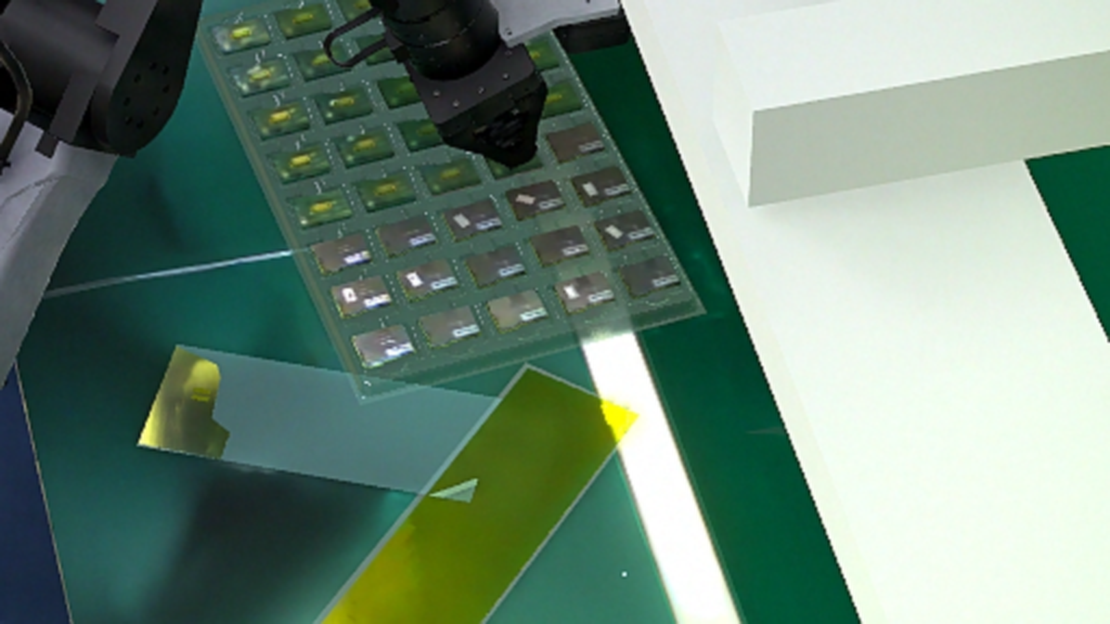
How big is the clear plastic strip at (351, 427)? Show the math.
Real span ≈ 17.7 cm
Edges: (156, 395), (463, 446)
Span in the image = √((463 - 156)² + (446 - 395)²) = 311 px
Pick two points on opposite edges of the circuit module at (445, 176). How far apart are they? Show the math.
Real span ≈ 3.0 cm
Edges: (425, 182), (474, 170)
Span in the image = √((474 - 425)² + (182 - 170)²) = 50 px
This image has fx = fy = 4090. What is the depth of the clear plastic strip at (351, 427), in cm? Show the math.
Distance from the camera = focal length · real span / span in the image = 4090 · 17.7 / 311 = 232.8 cm
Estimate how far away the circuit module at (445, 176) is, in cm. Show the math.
Distance from the camera = focal length · real span / span in the image = 4090 · 3.0 / 50 = 245.4 cm
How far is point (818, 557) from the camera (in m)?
2.224
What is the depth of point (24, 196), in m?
2.011
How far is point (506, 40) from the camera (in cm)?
231.2
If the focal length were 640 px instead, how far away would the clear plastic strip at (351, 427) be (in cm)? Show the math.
Distance from the camera = focal length · real span / span in the image = 640 · 17.7 / 311 = 36.4 cm
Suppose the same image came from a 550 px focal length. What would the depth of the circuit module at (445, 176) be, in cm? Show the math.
Distance from the camera = focal length · real span / span in the image = 550 · 3.0 / 50 = 33.0 cm
